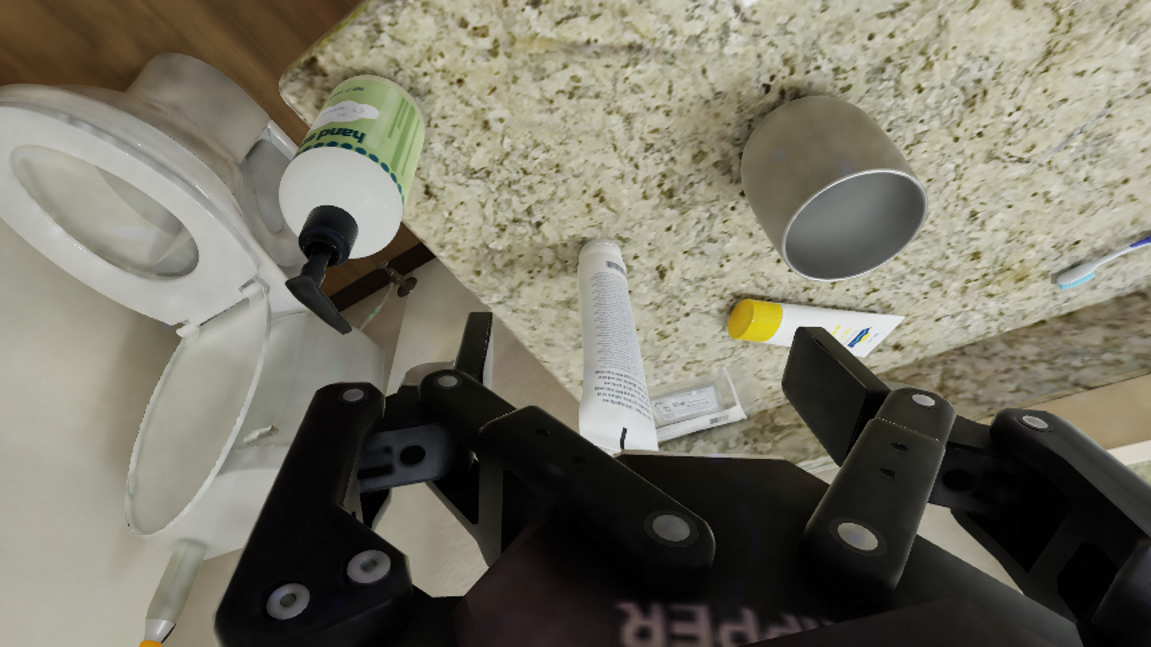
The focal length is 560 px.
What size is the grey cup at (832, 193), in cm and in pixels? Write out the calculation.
Actual span ≈ 12.1 cm
Edge pixels: (776, 108), (881, 265)
Apparent span = sqrt((881 - 776)^2 + (265 - 108)^2) = 189 px
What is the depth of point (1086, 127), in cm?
39.1
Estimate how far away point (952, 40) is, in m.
0.351
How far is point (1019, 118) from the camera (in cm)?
38.6
